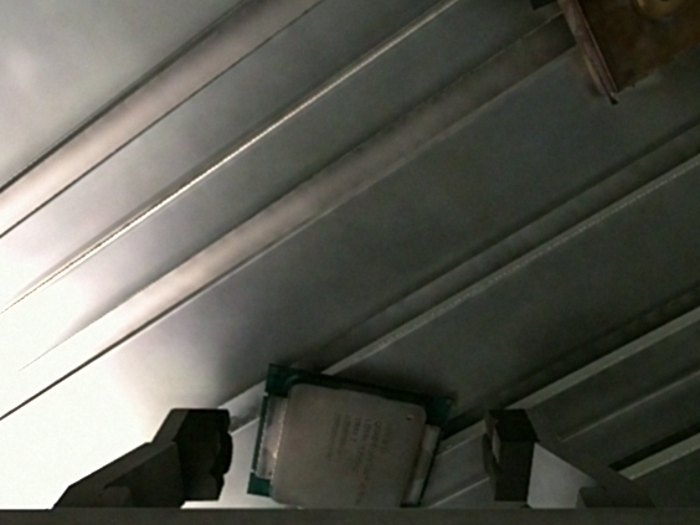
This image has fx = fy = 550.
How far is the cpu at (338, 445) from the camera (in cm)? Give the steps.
Real span ≈ 5.2 cm
Opposite edges: (258, 430), (434, 463)
Span in pixels = √((434 − 258)² + (463 − 430)²) = 179 px
Depth = focal length × real span ÷ span in pixels = 550 × 5.2 ÷ 179 = 16.0 cm
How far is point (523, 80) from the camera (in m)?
0.130
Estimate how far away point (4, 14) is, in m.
0.122
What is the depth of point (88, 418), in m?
0.159
